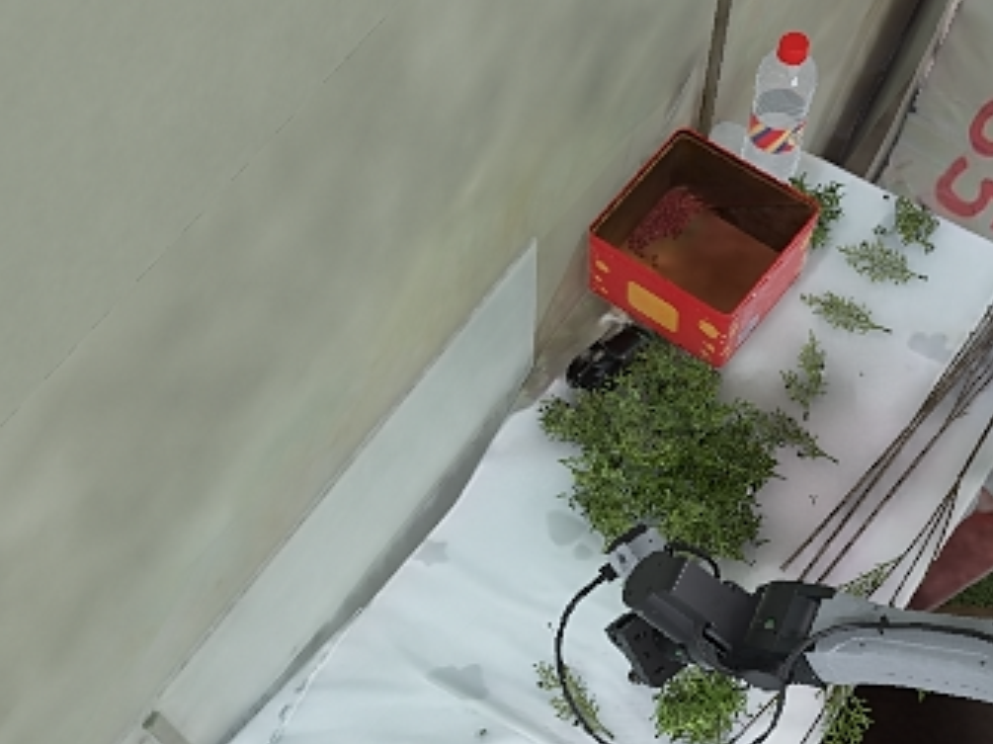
The width across the red open tin box at (703, 262) works out to 0.22 m.
